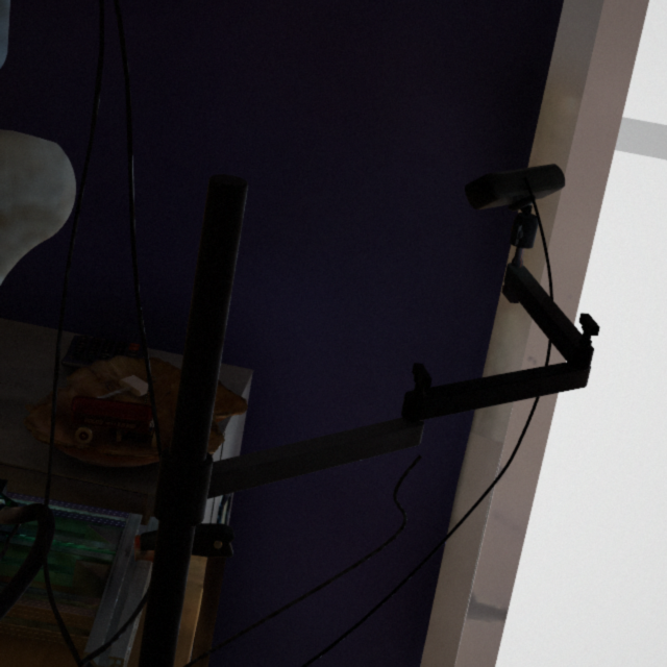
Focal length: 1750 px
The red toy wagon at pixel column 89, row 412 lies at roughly 215 cm from the camera.
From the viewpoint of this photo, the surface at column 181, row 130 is 241 cm away.
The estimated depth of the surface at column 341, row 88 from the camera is 237 cm.
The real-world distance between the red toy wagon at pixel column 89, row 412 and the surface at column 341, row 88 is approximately 57 cm.
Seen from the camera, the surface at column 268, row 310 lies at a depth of 249 cm.
